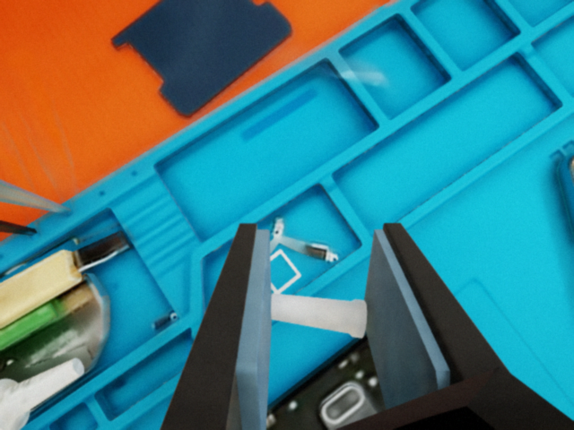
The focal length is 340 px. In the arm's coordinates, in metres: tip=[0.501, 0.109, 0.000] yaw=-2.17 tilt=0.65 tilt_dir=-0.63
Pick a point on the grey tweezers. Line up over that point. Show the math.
Grey tweezers: pixel (36, 201)
Going straight down, the gripper lands at: (302, 271)
Offset right in the picture ~ -0.095 m
Offset up in the picture ~ 0.025 m
Picture right, in the arm's axes = (cos(yaw), sin(yaw)) = (cos(-2.17), sin(-2.17)) = (-0.564, -0.826)
Picture up, in the arm's axes = (-sin(yaw), cos(yaw)) = (0.826, -0.564)
Move = offset right * picture right + offset up * picture up = -0.095 * (-0.564, -0.826) + 0.025 * (0.826, -0.564) = (0.074, 0.064) m
Target = tip + move = (0.501, 0.109) + (0.074, 0.064) = (0.575, 0.173) m
Length of the move = sqrt(0.074**2 + 0.064**2) = 0.098 m
Lined up before the move (within 0.02 m)? 0.098 >= 0.02, so no
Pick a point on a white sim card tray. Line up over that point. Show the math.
White sim card tray: pixel (286, 285)
Going straight down, the gripper lands at: (302, 271)
Offset right in the picture ~ -0.007 m
Offset up in the picture ~ -0.005 m
Picture right, in the arm's axes = (cos(yaw), sin(yaw)) = (cos(-2.17), sin(-2.17)) = (-0.564, -0.826)
Picture up, in the arm's axes = (-sin(yaw), cos(yaw)) = (0.826, -0.564)
Move = offset right * picture right + offset up * picture up = -0.007 * (-0.564, -0.826) + (-0.005) * (0.826, -0.564) = (0.000, 0.009) m
Target = tip + move = (0.501, 0.109) + (0.000, 0.009) = (0.501, 0.118) m
Length of the move = sqrt(0.000**2 + 0.009**2) = 0.009 m
Lined up before the move (within 0.02 m)? 0.009 < 0.02, so yes
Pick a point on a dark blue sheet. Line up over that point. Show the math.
Dark blue sheet: pixel (194, 70)
Going straight down, the gripper lands at: (302, 271)
Offset right in the picture ~ -0.049 m
Offset up in the picture ~ 0.091 m
Picture right, in the arm's axes = (cos(yaw), sin(yaw)) = (cos(-2.17), sin(-2.17)) = (-0.564, -0.826)
Picture up, in the arm's axes = (-sin(yaw), cos(yaw)) = (0.826, -0.564)
Move = offset right * picture right + offset up * picture up = -0.049 * (-0.564, -0.826) + 0.091 * (0.826, -0.564) = (0.103, -0.011) m
Target = tip + move = (0.501, 0.109) + (0.103, -0.011) = (0.604, 0.098) m
Length of the move = sqrt(0.103**2 + (-0.011)**2) = 0.104 m
Lined up before the move (within 0.02 m)? 0.104 >= 0.02, so no
